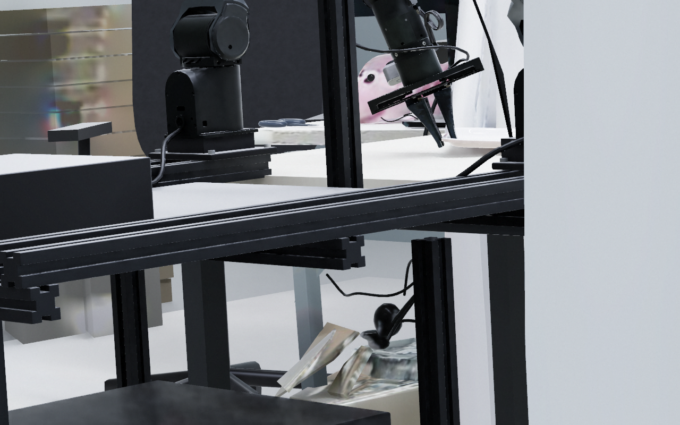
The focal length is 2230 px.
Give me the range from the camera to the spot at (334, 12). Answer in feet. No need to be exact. Approx. 8 feet.
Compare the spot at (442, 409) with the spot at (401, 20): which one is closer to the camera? The spot at (442, 409).
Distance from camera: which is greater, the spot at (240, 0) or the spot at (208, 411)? The spot at (240, 0).
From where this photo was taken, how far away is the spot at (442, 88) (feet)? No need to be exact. Approx. 10 feet.
